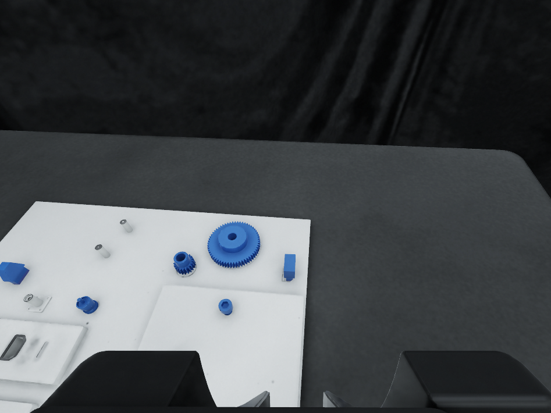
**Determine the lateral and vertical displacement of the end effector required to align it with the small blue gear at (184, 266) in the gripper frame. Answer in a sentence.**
To center the small blue gear at (184, 266) on the tool axis, the gripper moves 12.4 cm to the left and 1.3 cm down.

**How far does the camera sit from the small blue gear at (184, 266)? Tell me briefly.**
Somewhere near 31.0 cm.

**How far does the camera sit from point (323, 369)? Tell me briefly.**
Somewhere near 26.3 cm.

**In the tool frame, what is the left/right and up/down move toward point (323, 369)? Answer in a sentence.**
The alignment correction needed for point (323, 369) in the end effector's frame is 2.7 cm to the right and 8.3 cm down.

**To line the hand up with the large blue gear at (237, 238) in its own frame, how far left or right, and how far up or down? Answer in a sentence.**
It's 6.8 cm to the left and 1.3 cm up.

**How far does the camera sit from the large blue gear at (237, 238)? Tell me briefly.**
Somewhere near 32.3 cm.

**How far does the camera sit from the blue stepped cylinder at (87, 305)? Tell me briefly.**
Somewhere near 28.0 cm.

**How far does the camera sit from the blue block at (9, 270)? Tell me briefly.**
Somewhere near 29.7 cm.

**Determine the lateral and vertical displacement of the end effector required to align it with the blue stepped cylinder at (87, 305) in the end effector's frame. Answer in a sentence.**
The sideways and vertical offset from the gripper's axis to the blue stepped cylinder at (87, 305) is 21.0 cm to the left and 3.6 cm down.

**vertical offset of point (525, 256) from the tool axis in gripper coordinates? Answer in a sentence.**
The gripper's vertical error to point (525, 256), expressed in its own frame, is 1.4 cm down.

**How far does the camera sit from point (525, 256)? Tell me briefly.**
Somewhere near 33.8 cm.

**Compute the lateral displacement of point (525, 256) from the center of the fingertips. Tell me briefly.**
28.0 cm to the right, approximately.

